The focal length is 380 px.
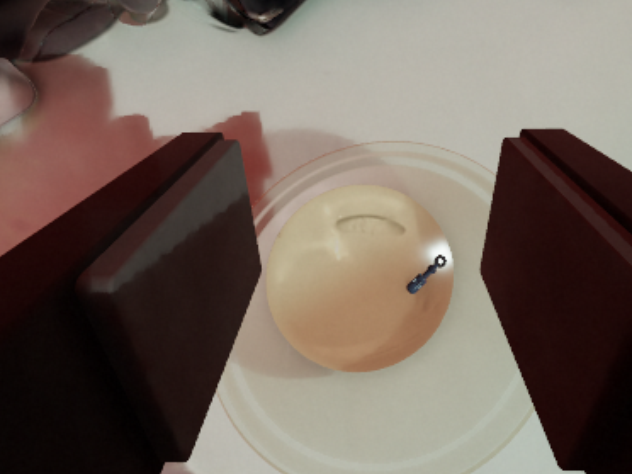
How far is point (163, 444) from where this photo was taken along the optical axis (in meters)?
0.045

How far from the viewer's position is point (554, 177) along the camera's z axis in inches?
1.69

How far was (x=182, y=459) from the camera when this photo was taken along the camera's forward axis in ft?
0.153

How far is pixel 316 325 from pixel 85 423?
0.168 metres

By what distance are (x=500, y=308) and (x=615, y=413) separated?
0.083 feet

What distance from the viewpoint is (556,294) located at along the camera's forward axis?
0.134 ft

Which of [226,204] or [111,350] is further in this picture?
[226,204]

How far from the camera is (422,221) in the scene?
195 mm

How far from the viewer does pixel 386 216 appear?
0.194 metres

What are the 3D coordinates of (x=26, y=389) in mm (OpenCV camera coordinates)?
(-20, 10, 30)

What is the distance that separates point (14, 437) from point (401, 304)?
0.606 ft

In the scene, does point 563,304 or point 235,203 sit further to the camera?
point 235,203

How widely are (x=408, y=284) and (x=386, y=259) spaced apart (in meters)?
0.017

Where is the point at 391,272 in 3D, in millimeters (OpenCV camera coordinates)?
(41, 18, 198)

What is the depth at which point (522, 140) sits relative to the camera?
54mm

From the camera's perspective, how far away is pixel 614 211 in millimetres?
35

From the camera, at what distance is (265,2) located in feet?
0.545

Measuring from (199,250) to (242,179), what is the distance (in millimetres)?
19

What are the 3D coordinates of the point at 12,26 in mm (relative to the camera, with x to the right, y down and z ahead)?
(-99, -71, 136)
